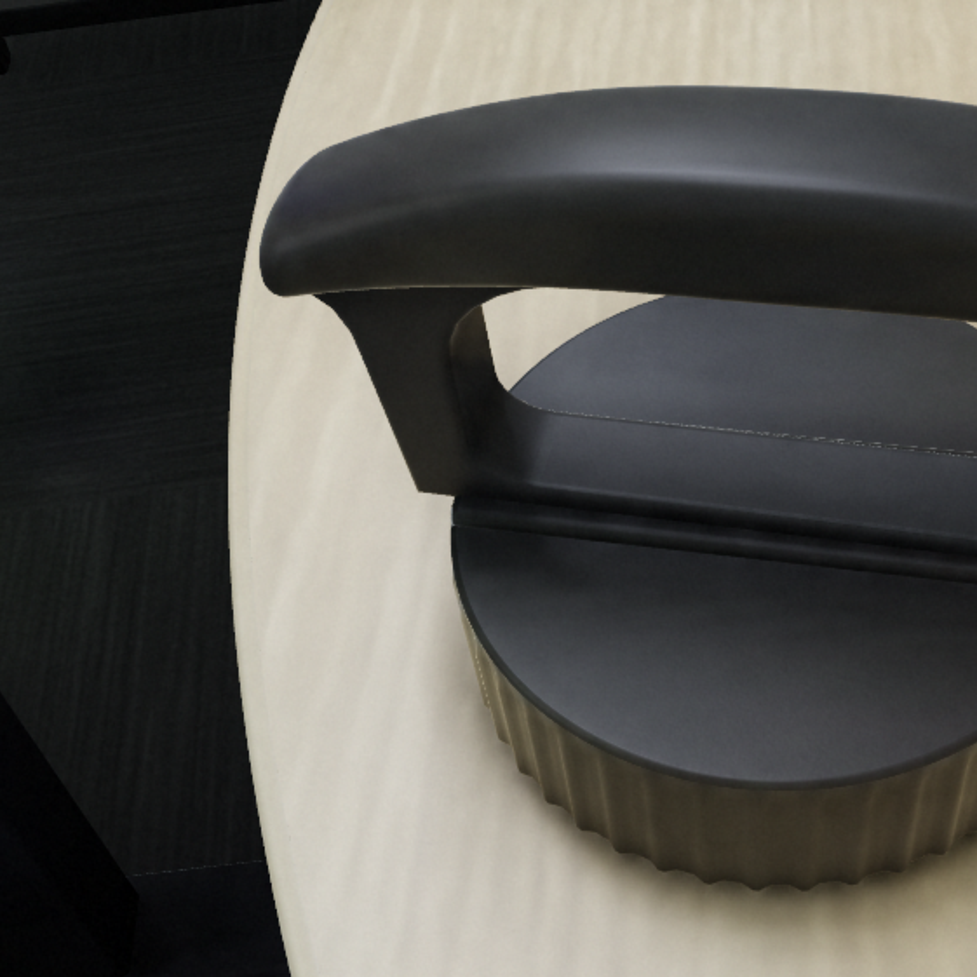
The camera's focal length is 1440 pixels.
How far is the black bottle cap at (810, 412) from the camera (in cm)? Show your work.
Actual size ≈ 7.4 cm
Edge pixels: (810, 89), (810, 889)
Size in the image = 889 - 89 = 800 px
Depth = focal length * actual size / size in the image = 1440 * 7.4 / 800 = 13.3 cm
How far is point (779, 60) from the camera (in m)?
0.23
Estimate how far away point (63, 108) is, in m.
1.47
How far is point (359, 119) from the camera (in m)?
0.23
